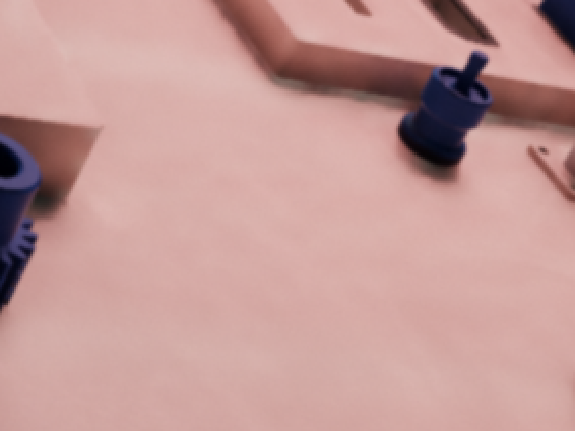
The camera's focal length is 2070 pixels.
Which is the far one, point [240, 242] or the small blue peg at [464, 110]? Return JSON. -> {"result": "small blue peg at [464, 110]"}
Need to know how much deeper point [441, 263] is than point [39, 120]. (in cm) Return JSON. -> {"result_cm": 5.3}
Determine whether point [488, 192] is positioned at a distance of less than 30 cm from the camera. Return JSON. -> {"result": false}
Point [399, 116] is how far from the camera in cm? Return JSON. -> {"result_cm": 40.7}
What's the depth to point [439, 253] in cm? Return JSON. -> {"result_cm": 36.8}
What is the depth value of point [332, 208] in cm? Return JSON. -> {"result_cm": 36.3}
